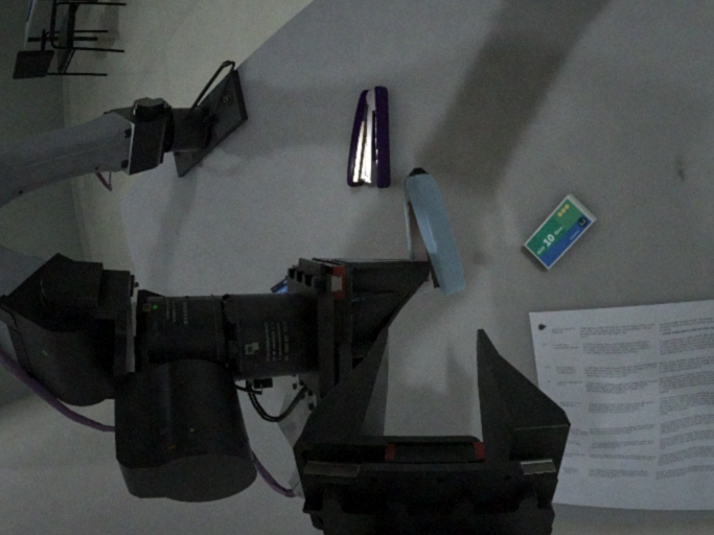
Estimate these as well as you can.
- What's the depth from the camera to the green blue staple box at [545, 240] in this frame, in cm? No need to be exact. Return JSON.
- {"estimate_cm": 29}
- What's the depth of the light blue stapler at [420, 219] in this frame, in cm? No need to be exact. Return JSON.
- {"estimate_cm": 29}
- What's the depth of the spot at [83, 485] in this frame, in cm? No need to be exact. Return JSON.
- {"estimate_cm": 80}
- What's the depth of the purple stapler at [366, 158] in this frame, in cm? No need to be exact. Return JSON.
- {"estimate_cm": 37}
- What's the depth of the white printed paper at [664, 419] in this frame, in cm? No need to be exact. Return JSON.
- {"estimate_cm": 26}
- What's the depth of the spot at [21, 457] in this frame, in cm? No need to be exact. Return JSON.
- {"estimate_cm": 114}
